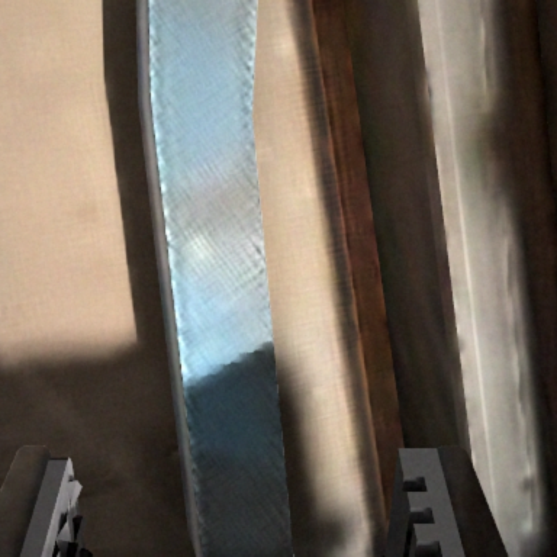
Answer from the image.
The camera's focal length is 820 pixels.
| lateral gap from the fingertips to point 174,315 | left by 0.9 centimetres |
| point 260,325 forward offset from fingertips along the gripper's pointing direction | 2.5 centimetres |
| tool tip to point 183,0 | 6.2 centimetres |
